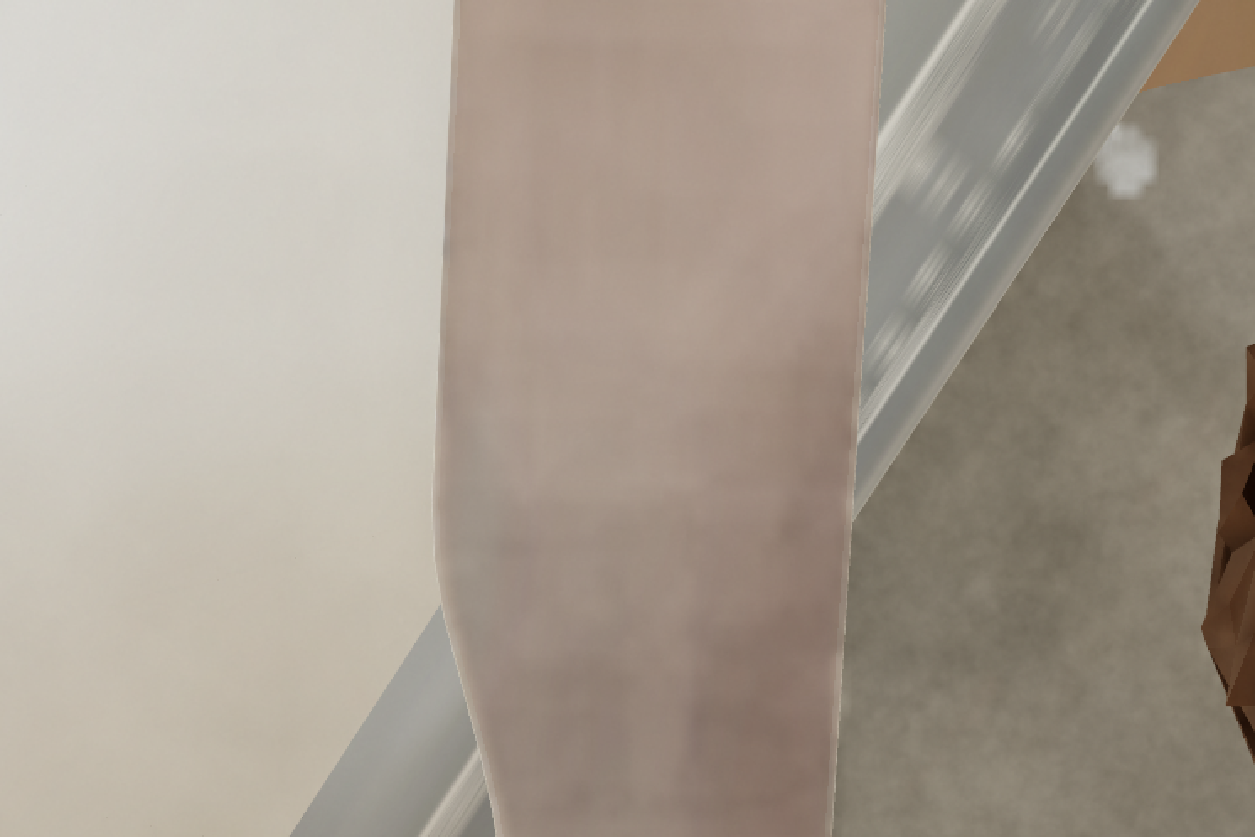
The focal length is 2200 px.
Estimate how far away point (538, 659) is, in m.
0.113
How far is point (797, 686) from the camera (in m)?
0.113
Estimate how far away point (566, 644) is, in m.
0.113
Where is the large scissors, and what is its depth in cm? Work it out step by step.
Location: (640, 106)
Edges: (433, 545), (846, 581)
Size in pixels = sqrt((846 - 433)^2 + (581 - 545)^2) = 415 px
Physical size ≈ 2.1 cm
Depth = focal length * physical size / size in pixels = 2200 * 2.1 / 415 = 11.1 cm
